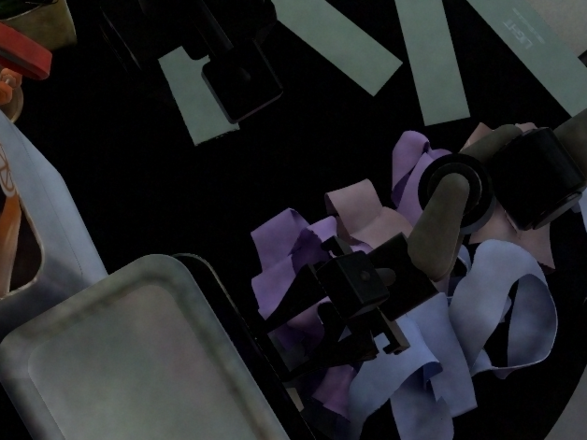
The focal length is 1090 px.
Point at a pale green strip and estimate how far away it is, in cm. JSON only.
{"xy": [440, 64], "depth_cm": 117.5}
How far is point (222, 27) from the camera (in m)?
0.77
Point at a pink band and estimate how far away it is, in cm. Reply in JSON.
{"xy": [354, 199], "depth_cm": 110.0}
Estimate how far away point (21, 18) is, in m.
1.07
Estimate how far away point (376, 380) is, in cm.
99.9
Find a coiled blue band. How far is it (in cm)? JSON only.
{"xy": [482, 316], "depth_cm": 104.1}
